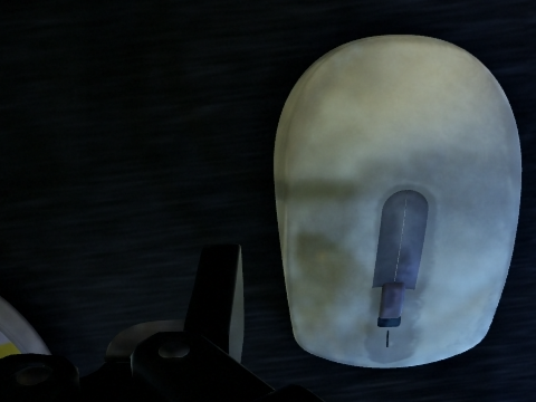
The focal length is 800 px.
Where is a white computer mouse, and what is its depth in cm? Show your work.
Location: (423, 118)
Edges: (275, 201), (520, 201)
Size in the image = 520 - 275 = 245 px
Physical size ≈ 5.9 cm
Depth = focal length * physical size / size in the image = 800 * 5.9 / 245 = 19.3 cm
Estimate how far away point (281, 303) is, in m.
0.234
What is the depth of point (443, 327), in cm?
21.2
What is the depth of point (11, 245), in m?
0.225
